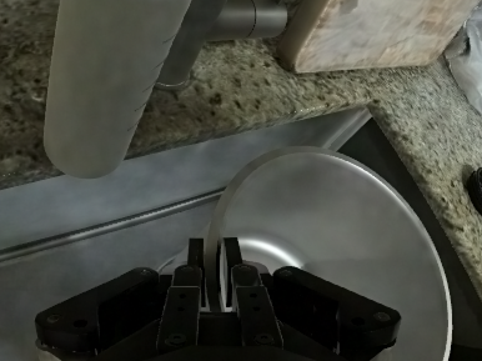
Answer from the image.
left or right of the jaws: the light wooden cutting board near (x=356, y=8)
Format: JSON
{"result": "right"}
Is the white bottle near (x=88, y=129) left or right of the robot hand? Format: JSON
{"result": "left"}
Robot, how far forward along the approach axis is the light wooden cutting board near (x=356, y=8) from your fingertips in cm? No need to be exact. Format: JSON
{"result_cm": 19}
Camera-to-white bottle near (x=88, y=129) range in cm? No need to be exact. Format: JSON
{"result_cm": 22}
